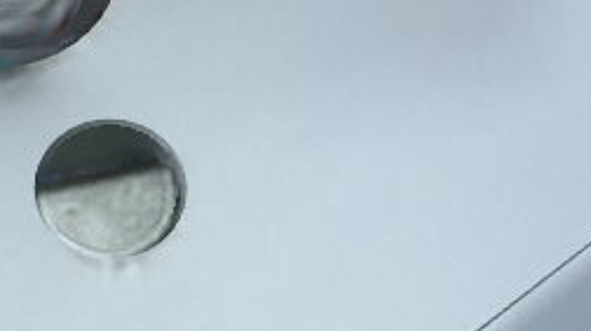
Please tell me the depth of the small silver disc at (141, 203) as seen from the camera. Measure in cm. A rough figure will do.

14 centimetres or so.

Please tell me the depth of the point at (127, 193) as seen from the camera. Measure in cm. A rough figure will do.

14 centimetres or so.

Please tell me the depth of the point at (153, 149) as seen from the camera. Measure in cm. A rough figure will do.

14 centimetres or so.

Please tell me the depth of the point at (62, 139) as seen from the camera. Measure in cm. A rough figure will do.

14 centimetres or so.

Please tell me the depth of the point at (83, 196) as seen from the camera. Measure in cm. A rough figure will do.

13 centimetres or so.

Please tell me the depth of the point at (177, 196) as seen from the camera. Measure in cm. A rough figure will do.

14 centimetres or so.

In this photo, does the point at (48, 181) lie less than 6 centimetres from the point the shot was taken from? Write 1 for yes and 0 for no.

0

